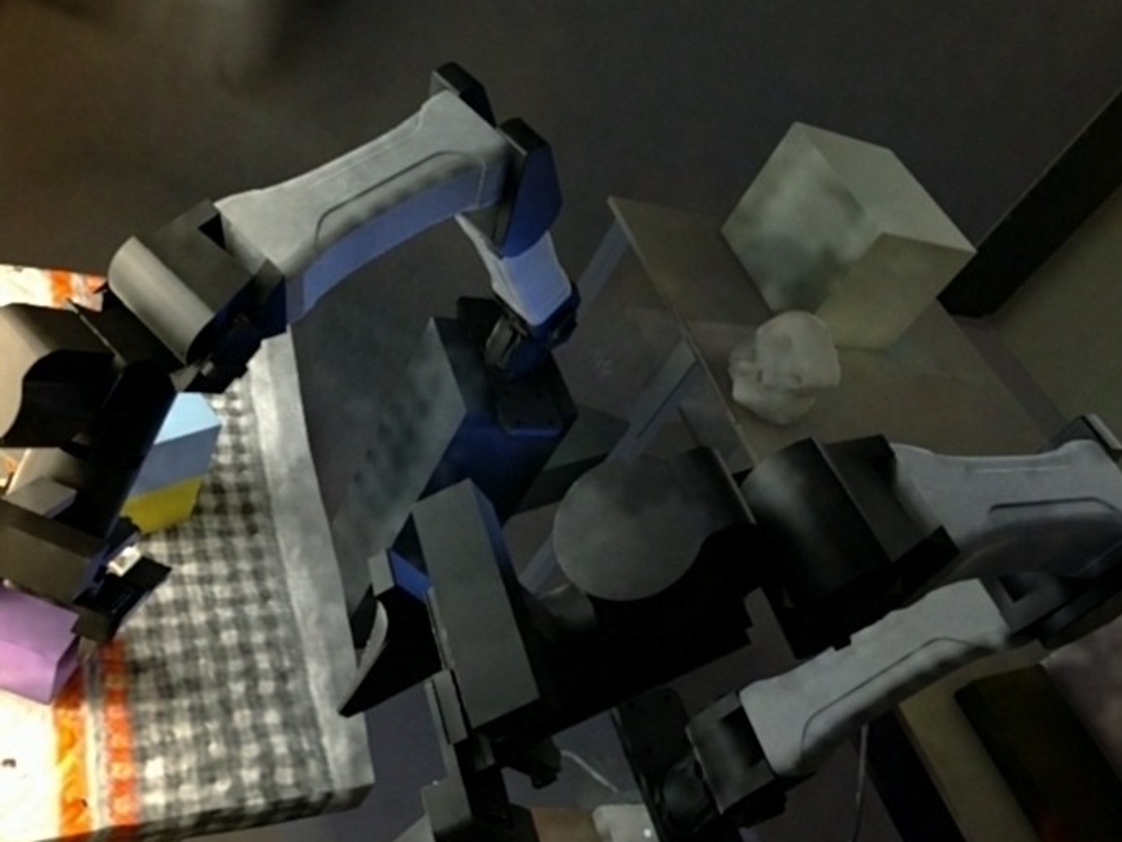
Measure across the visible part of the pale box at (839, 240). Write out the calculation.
Actual span ≈ 35.6 cm
Edges: (762, 169), (920, 314)
Span in pixels = sqrt((920 - 762)^2 + (314 - 169)^2) = 214 px
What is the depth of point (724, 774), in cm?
66.6
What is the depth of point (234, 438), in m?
0.80
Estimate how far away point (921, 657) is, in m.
0.60
